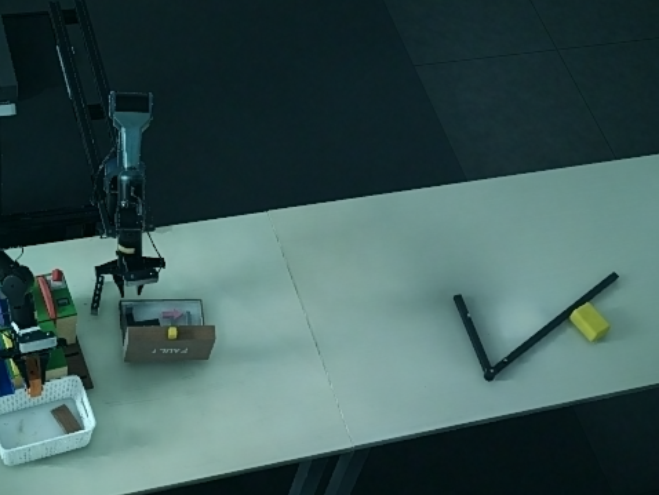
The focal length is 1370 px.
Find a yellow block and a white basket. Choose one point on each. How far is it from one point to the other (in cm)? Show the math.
Yellow block: pixel (594, 320), depth ≈ 348.8 cm
White basket: pixel (22, 439), depth ≈ 305.7 cm
Difference in the image plane ≈ 139.4 cm
Depth difference = 348.8 - 305.7 = 43.1 cm
Straight-line distance = √(difference in the image plane² + depth difference²) = √(139.4² + 43.1²) = 145.9 cm
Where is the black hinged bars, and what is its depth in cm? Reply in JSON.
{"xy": [501, 366], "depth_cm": 338.4}
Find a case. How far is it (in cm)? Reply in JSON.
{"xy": [200, 342], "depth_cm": 313.7}
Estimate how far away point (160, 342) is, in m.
3.111
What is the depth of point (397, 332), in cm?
340.5
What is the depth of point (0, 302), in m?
3.099
